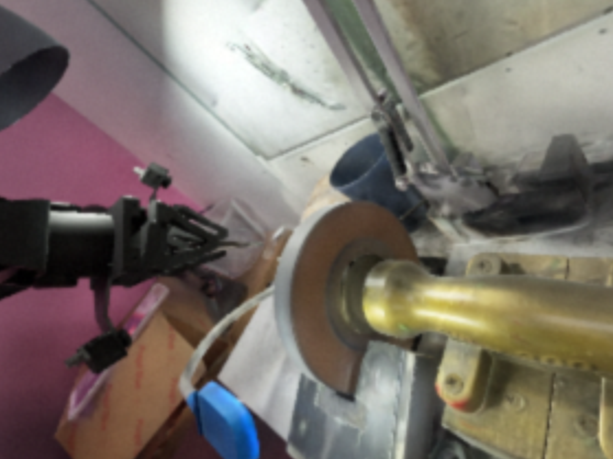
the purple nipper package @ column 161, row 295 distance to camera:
52.7 centimeters
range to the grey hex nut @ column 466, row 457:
20.5 centimeters
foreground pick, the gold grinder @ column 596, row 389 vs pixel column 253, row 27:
the gold grinder @ column 596, row 389
